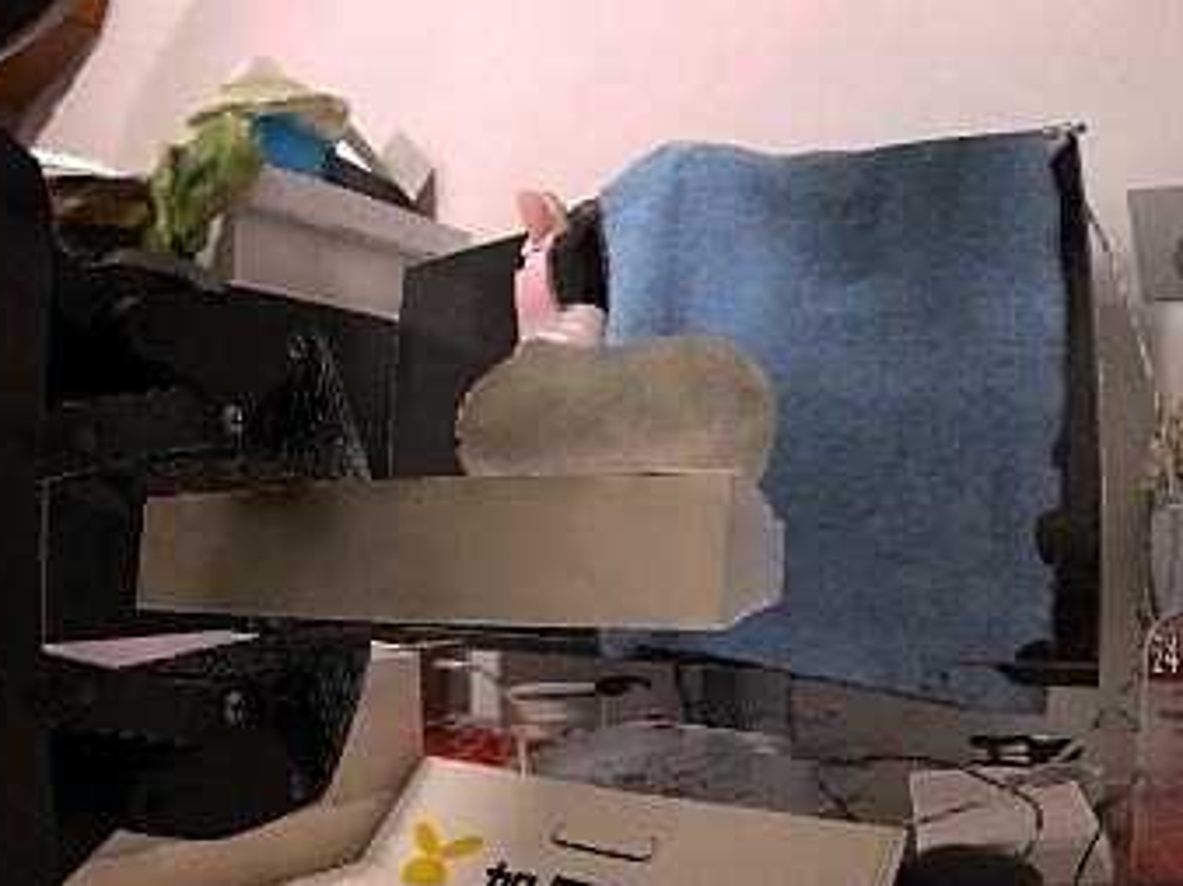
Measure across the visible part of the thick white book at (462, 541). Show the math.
True span ≈ 2.5 cm
Edge pixels: (462, 476), (462, 622)
Apparent span = 622 − 476 = 146 px
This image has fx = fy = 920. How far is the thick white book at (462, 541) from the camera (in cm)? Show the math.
Distance = focal length × true span ÷ apparent span = 920 × 2.5 ÷ 146 = 15.8 cm
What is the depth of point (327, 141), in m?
0.784
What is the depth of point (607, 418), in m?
0.182
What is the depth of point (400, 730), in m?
0.489
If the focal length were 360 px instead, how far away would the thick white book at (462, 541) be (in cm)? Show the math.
Distance = focal length × true span ÷ apparent span = 360 × 2.5 ÷ 146 = 6.2 cm
